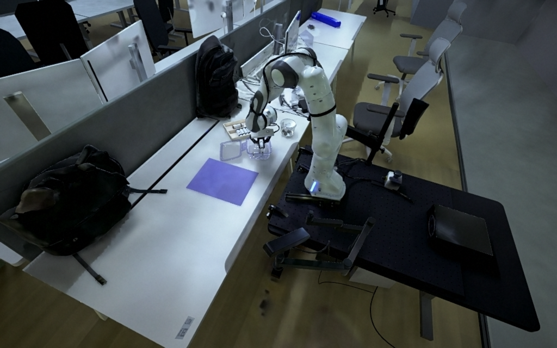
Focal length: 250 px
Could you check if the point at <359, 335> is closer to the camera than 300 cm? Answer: Yes.
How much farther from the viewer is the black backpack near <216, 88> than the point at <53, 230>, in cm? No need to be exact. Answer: 82 cm.
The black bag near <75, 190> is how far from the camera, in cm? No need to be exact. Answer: 97 cm.
